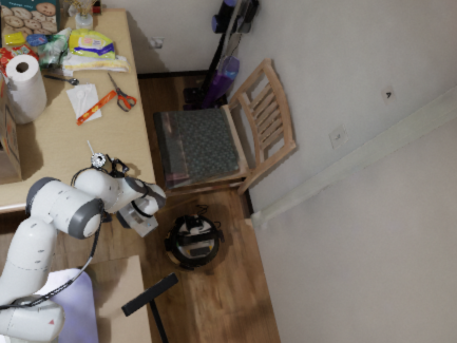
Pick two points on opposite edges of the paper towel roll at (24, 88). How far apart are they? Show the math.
Real size ≈ 14.3 cm
Opposite edges: (7, 92), (43, 84)
Apparent size = √((43 − 7)² + (92 − 84)²) = 37 px
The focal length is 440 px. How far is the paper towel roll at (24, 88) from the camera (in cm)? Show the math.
Depth = focal length × real size ÷ apparent size = 440 × 14.3 ÷ 37 = 170.1 cm
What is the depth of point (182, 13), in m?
2.297
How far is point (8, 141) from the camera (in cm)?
151.9
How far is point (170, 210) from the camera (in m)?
2.594
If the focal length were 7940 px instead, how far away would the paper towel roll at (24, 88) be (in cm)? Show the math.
Depth = focal length × real size ÷ apparent size = 7940 × 14.3 ÷ 37 = 3068.7 cm
